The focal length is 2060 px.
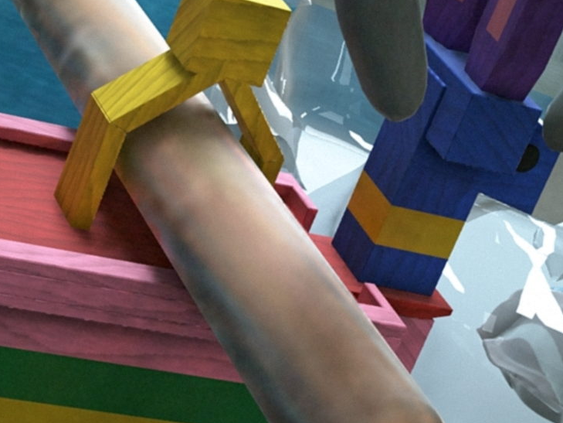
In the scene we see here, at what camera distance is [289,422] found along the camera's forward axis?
39.1 centimetres

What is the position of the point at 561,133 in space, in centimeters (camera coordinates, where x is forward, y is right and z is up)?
(44.8, 6.1, 1.7)

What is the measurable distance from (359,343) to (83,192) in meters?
0.103

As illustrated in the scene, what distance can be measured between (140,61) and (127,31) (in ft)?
0.058

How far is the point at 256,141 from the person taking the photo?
19.05 inches

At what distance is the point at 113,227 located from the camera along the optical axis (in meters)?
0.486

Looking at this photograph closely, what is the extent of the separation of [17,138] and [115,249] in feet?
0.161

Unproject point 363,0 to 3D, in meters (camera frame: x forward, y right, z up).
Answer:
(0.406, 0.016, 0.042)

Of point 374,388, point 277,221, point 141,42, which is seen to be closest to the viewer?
point 374,388

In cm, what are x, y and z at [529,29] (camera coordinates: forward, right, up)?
(47.9, 5.8, 4.2)

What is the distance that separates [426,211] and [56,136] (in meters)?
0.094

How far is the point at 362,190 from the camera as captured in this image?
519mm

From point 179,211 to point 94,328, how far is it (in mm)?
34

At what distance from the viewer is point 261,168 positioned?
0.488 m

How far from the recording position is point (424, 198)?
1.663 feet

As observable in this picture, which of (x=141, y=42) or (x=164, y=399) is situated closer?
(x=164, y=399)

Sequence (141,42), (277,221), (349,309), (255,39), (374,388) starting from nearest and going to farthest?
(374,388)
(349,309)
(277,221)
(255,39)
(141,42)

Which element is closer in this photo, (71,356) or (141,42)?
(71,356)

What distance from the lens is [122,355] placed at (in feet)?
1.533

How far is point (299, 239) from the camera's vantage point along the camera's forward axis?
1.421 feet

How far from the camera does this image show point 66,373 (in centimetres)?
46.4

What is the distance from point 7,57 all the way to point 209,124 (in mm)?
426

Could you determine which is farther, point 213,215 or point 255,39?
point 255,39
